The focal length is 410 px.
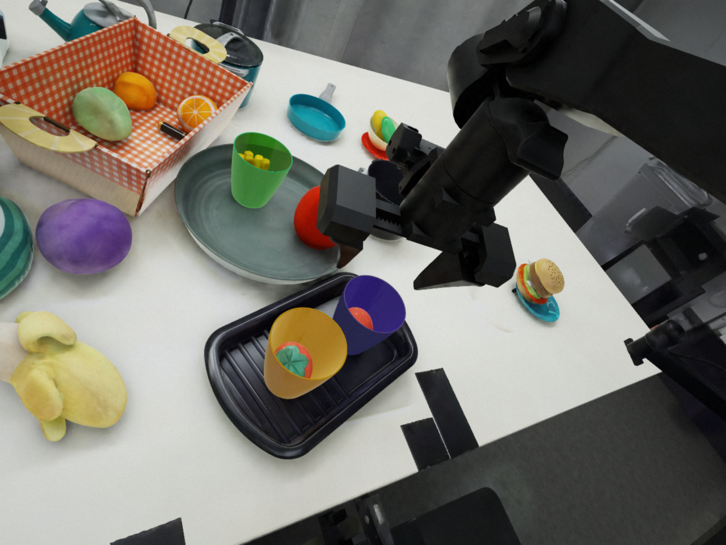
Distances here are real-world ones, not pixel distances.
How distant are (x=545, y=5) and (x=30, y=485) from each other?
469 millimetres

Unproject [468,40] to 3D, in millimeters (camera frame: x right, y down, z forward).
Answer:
(83, -183, 323)

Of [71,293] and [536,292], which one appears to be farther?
[536,292]

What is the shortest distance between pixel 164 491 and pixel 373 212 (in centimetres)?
29.1

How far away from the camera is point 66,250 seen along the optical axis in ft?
1.26

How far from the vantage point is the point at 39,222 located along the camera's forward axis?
391 millimetres

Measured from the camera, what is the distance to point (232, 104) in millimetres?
563

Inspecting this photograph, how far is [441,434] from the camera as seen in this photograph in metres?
0.50

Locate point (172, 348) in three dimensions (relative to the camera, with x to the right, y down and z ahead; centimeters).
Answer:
(-19.5, 7.8, 41.9)

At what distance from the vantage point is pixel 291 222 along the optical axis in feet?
1.96

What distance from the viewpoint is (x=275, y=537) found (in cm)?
103.3

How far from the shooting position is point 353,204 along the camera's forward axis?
31.4 cm

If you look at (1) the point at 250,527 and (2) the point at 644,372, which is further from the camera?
(2) the point at 644,372

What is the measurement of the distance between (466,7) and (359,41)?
0.45 meters

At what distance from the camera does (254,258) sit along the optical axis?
1.733 feet

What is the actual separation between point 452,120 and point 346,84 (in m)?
0.32

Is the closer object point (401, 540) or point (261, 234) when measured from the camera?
point (401, 540)
